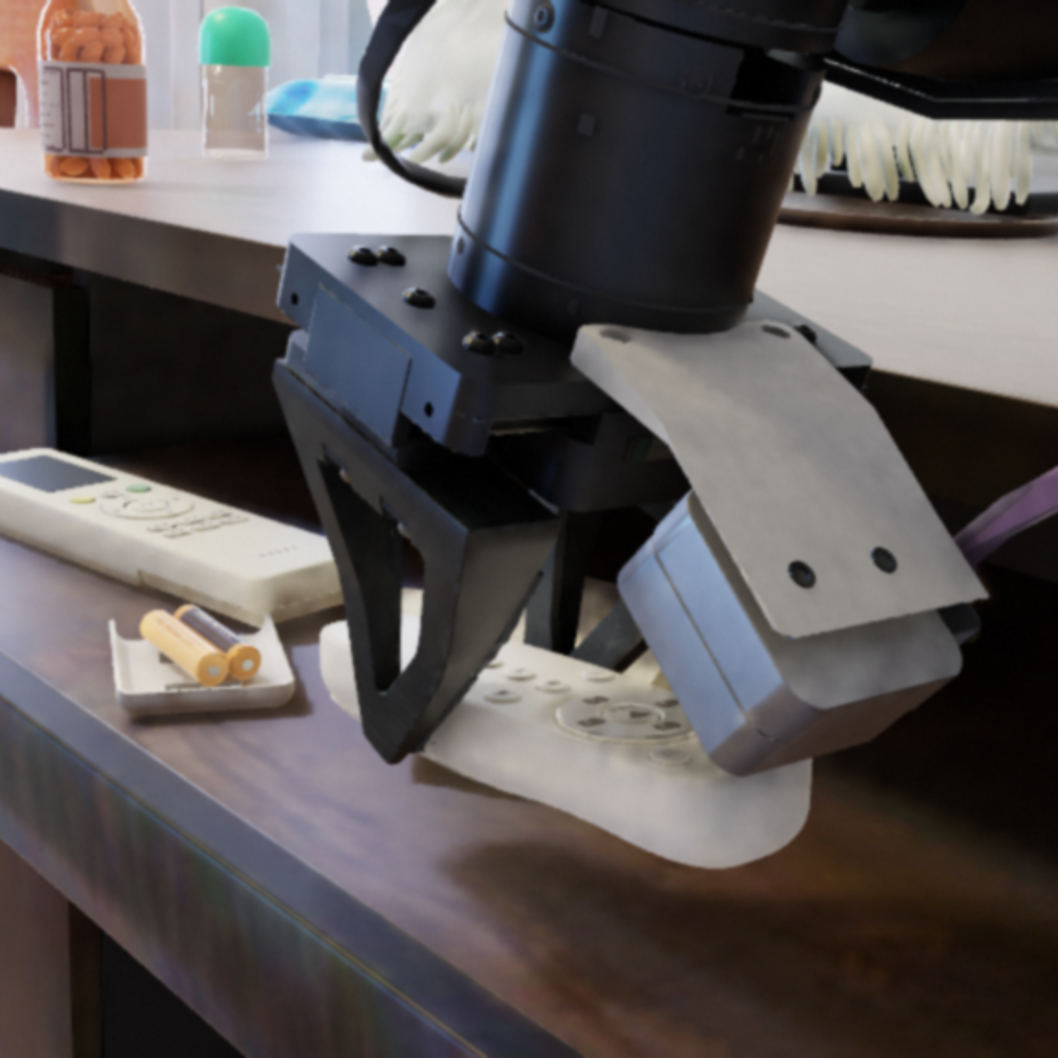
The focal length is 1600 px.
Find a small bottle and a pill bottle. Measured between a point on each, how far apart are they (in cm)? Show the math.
Small bottle: pixel (236, 101), depth: about 89.7 cm
Pill bottle: pixel (74, 109), depth: about 69.8 cm
Gap across the image: about 6.6 cm
Depth gap = 89.7 - 69.8 = 19.9 cm
Total distance = sqrt(gap across the image^2 + depth gap^2) = sqrt(6.6^2 + 19.9^2) = 21.0 cm
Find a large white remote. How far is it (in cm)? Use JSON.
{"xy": [281, 585], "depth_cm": 51.6}
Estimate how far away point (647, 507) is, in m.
0.332
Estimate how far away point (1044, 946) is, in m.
0.355
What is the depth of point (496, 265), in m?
0.281
